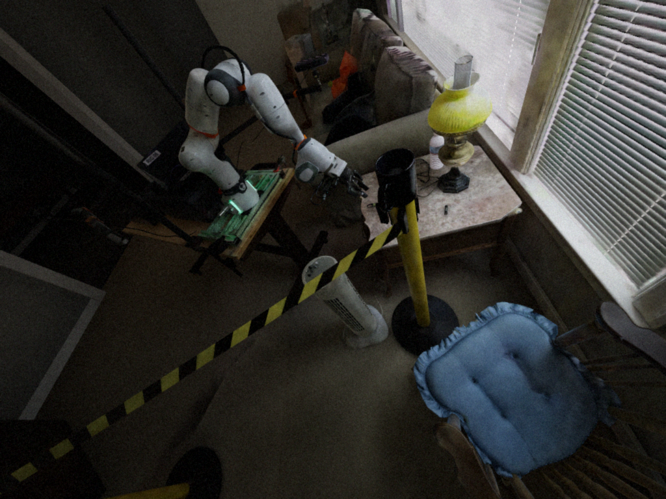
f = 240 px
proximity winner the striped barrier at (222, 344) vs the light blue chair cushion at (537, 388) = The striped barrier.
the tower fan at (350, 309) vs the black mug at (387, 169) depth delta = 48.9 centimetres.
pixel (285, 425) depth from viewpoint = 129.9 centimetres.
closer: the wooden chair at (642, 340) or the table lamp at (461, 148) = The wooden chair.
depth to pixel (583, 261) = 81.4 centimetres.
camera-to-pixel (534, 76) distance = 86.6 centimetres.
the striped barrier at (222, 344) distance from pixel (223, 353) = 131.6 centimetres.
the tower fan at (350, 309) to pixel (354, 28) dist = 232.7 centimetres.
